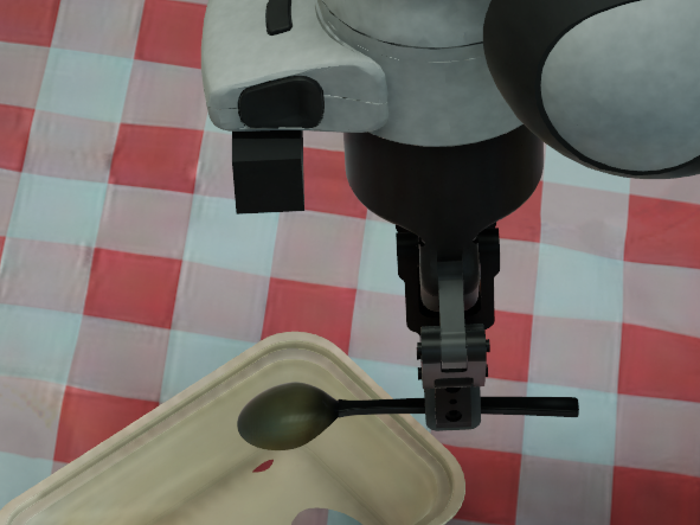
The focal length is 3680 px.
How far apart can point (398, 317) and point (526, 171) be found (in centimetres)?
29.8

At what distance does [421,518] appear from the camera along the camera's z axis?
1.540 meters

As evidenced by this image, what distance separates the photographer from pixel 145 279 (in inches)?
64.89

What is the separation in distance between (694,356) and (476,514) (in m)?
0.137

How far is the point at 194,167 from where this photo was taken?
66.62 inches

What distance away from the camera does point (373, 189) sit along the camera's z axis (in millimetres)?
1363

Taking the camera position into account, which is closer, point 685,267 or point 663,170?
point 663,170

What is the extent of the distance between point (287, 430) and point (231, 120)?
176 millimetres

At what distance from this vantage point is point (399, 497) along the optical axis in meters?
1.560

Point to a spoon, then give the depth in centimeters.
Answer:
[281, 407], 146.7 centimeters

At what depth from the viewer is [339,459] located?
1580 mm

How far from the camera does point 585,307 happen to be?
1663mm

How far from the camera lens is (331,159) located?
170.5cm

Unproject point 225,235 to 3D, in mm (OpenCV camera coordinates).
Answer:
(-56, -12, 1671)

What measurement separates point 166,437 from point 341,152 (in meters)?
0.220

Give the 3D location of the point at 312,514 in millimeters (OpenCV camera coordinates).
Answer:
(-16, 108, 1575)

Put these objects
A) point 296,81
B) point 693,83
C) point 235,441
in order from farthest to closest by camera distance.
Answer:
1. point 235,441
2. point 296,81
3. point 693,83

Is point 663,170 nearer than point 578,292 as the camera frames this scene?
Yes
